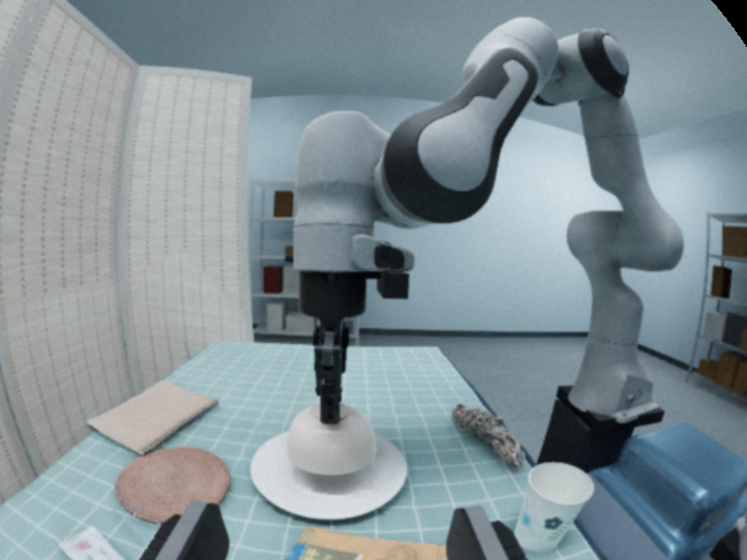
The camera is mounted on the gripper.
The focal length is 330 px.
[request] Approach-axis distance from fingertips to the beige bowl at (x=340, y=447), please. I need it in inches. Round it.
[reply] Approximately 10 inches.
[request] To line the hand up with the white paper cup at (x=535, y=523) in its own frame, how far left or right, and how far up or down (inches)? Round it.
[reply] You'd move 7 inches right and 7 inches down.
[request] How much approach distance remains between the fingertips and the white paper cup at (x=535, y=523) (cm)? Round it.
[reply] That'd be 13 centimeters.
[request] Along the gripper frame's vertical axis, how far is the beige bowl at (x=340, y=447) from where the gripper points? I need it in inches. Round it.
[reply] The gripper should go 5 inches down.
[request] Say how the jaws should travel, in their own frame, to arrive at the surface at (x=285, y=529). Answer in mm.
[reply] Shift 67 millimeters left, 207 millimeters down and 179 millimeters forward.
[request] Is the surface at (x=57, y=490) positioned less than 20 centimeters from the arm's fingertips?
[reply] no
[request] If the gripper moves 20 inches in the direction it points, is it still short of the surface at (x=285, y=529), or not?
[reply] no
